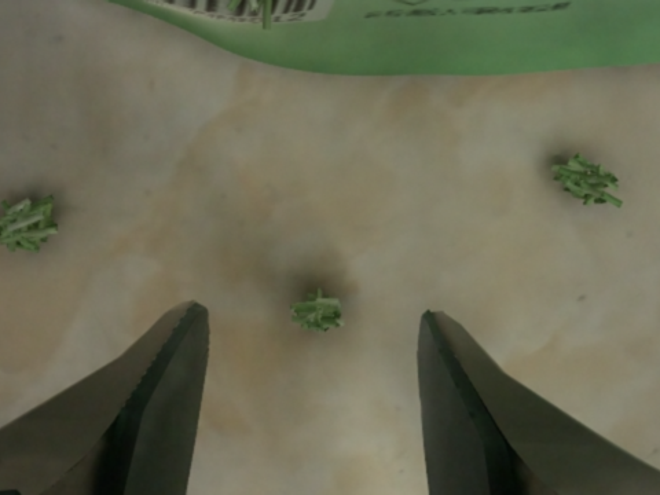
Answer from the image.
Operator: Would point [536, 363] be farther from the viewpoint than point [165, 431]? Write 1 for yes and 0 for no.
Robot: 1
Operator: Can you tell if point [602, 168] is more than 9.3 cm away from the camera? Write 1 for yes and 0 for no.
Robot: 1
Operator: Find the depth of point [81, 396]. Use centimetres. Digits only.
Robot: 9.8
Operator: Camera-to-point [627, 241] range, in centimetres? Digits only.
Robot: 18.6
Operator: From the camera, how far is point [233, 465], in centimetres? Digits only.
Robot: 19.7
Operator: Give me the depth of point [0, 54]. Use centimetres. Digits only.
Robot: 17.6
Operator: distance from point [81, 396] to point [602, 168], in centimetres? Digits only.
Robot: 12.1
